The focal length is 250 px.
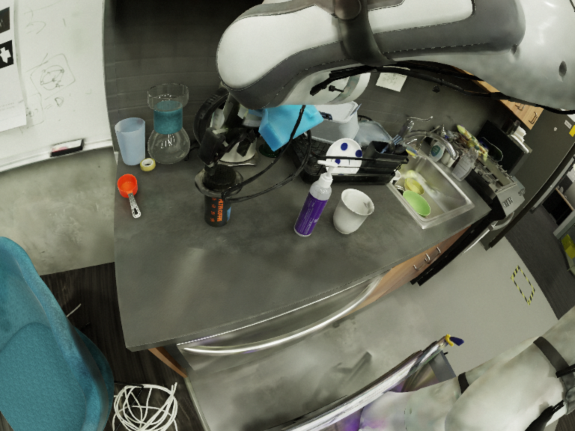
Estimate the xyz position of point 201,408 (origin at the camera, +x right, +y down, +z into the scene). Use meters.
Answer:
(-0.402, 0.904, 0.898)

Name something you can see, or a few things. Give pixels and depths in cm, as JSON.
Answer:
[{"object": "dark cylinder", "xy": [222, 212], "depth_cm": 54.5}, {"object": "dishwasher door", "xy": [257, 345], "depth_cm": 48.9}, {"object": "blue plastic cup", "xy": [132, 155], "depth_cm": 60.9}, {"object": "purple bottle", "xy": [303, 224], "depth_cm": 59.2}, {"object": "glass coffee maker", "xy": [172, 96], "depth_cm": 61.4}, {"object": "white cup", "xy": [350, 200], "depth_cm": 66.6}]

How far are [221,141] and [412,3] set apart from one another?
321mm

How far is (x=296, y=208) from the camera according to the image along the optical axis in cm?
68.6

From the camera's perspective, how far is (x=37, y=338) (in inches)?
20.96

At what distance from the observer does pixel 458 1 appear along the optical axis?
0.272 feet

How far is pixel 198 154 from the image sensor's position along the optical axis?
1.260 feet

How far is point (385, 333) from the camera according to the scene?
1400 mm

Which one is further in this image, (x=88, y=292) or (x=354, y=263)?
(x=88, y=292)

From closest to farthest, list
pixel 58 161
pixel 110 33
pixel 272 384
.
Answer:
1. pixel 110 33
2. pixel 58 161
3. pixel 272 384

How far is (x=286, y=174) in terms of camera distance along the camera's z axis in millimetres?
776

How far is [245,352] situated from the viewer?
0.477 metres

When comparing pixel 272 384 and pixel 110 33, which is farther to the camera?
pixel 272 384

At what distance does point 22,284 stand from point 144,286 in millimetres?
594

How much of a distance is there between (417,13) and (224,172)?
0.456m

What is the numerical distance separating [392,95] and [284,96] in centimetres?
104.9

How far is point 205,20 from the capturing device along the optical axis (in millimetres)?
506

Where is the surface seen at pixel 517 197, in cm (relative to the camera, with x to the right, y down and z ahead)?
(162.2, -12.9, 125.9)
